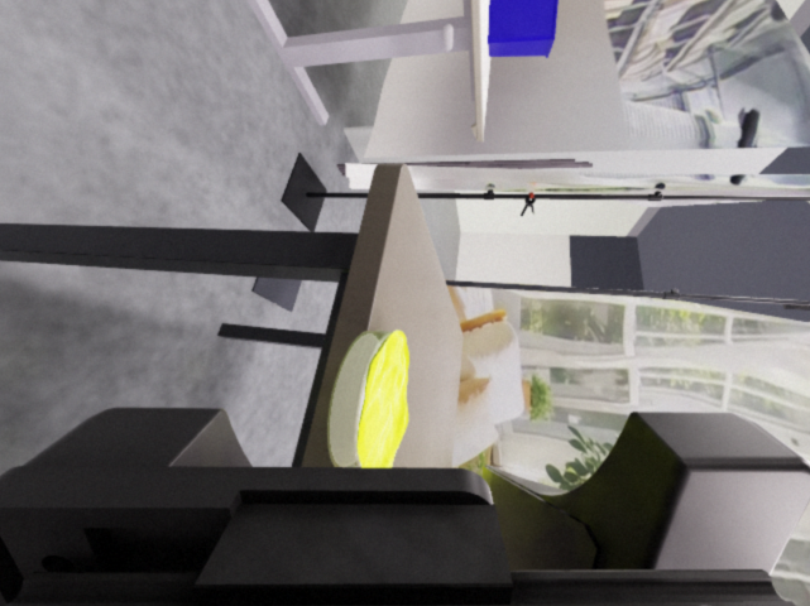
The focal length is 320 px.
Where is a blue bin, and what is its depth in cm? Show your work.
Pixel: (519, 37)
Edge pixels: (489, 18), (555, 19)
Size in the image = sqrt((555 - 489)^2 + (19 - 18)^2) = 66 px
Physical size: about 24.4 cm
Distance = focal length * physical size / size in the image = 320 * 24.4 / 66 = 118.3 cm
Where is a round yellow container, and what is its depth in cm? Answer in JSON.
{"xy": [363, 385], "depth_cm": 17.2}
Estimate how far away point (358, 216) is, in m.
1.89
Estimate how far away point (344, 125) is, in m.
1.67
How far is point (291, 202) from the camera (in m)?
1.26
